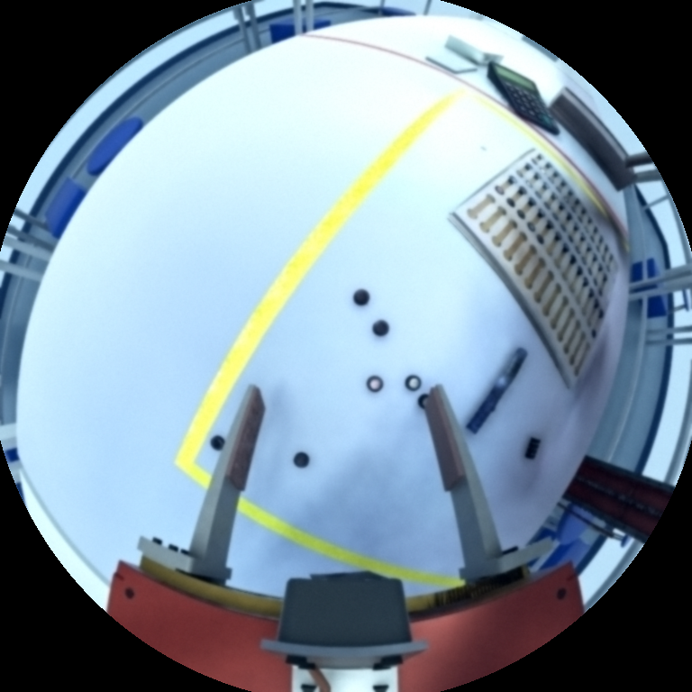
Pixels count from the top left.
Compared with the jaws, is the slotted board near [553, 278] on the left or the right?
right
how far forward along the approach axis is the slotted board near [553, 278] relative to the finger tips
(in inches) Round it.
approximately 4 inches
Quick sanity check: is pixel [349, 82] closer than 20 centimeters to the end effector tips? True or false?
false
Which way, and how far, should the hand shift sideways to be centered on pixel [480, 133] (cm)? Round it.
16 centimeters right
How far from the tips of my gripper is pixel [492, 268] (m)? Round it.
approximately 0.16 meters
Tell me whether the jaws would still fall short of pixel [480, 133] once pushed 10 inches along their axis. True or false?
false
